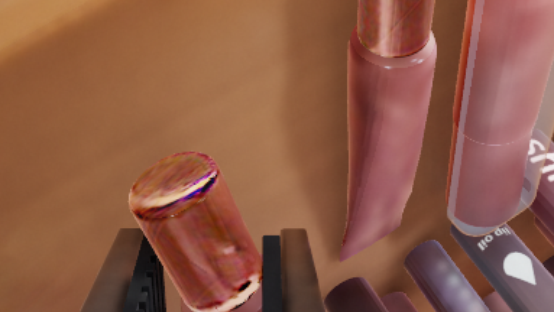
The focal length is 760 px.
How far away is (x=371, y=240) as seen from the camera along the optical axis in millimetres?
244

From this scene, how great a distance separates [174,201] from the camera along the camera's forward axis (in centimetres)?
11.5

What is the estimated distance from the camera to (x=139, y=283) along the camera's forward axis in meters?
0.117

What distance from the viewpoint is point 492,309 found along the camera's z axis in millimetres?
331

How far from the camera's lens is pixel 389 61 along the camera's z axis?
0.532 feet

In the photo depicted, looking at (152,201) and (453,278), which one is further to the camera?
(453,278)

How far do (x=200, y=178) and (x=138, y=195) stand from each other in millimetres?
10

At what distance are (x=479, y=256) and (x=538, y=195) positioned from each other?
0.033 metres

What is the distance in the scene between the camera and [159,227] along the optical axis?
0.115 metres

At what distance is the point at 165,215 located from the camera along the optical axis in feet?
0.373

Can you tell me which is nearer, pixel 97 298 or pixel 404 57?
pixel 97 298

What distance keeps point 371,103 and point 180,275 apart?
0.226 feet

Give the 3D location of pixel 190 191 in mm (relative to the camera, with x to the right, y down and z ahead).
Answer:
(-13, 5, 116)

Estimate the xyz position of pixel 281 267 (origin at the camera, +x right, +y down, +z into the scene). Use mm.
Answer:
(1, 18, 122)

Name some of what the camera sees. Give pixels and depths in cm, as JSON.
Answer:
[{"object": "gloss", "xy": [447, 278], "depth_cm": 25.9}, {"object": "large pink tube", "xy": [534, 67], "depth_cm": 17.7}]

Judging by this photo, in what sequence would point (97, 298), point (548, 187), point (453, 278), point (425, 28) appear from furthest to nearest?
point (453, 278) > point (548, 187) > point (425, 28) > point (97, 298)

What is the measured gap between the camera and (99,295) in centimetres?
11.2

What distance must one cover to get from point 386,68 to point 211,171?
0.059 meters
